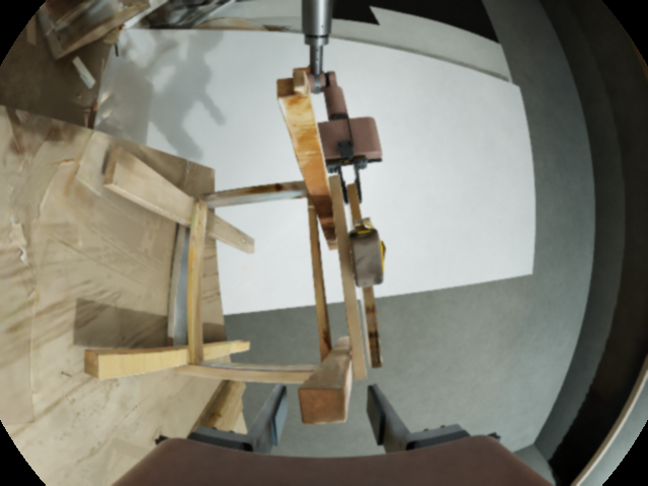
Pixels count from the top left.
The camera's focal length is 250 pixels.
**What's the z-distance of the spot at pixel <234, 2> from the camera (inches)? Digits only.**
39.0

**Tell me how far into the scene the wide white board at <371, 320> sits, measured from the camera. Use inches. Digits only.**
14.9

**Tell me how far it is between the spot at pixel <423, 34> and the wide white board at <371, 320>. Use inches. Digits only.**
72.1

